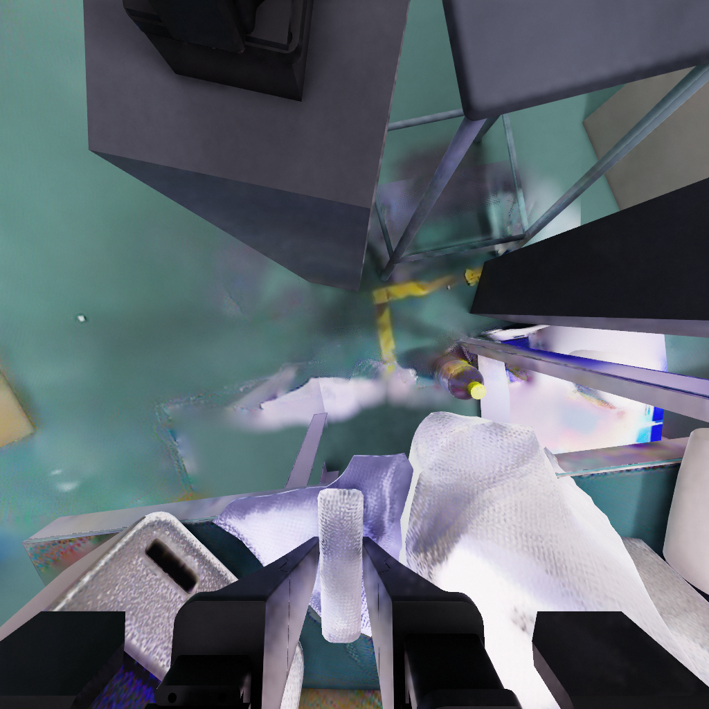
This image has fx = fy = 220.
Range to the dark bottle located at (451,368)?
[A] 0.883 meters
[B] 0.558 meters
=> [B]
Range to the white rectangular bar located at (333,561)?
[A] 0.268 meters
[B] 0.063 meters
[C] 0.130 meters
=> [C]
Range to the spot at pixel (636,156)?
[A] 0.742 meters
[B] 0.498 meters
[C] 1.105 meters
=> [B]
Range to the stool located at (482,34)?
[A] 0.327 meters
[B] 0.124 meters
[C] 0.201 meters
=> [C]
